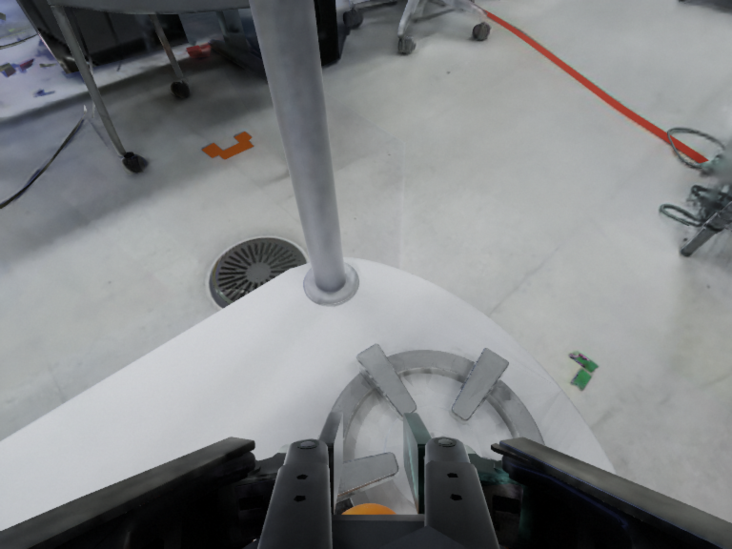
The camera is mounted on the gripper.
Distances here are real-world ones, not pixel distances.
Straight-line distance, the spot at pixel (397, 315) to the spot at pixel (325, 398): 8.1 centimeters.
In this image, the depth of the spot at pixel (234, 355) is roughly 26.0 centimeters.
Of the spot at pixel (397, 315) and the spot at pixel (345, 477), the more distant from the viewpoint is the spot at pixel (397, 315).
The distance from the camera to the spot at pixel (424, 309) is 28.2 centimeters.
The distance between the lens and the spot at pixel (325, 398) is 24.1 centimeters.
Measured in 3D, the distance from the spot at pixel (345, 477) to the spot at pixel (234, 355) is 11.8 centimeters.
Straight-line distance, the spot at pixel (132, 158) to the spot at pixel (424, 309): 114.0 centimeters.
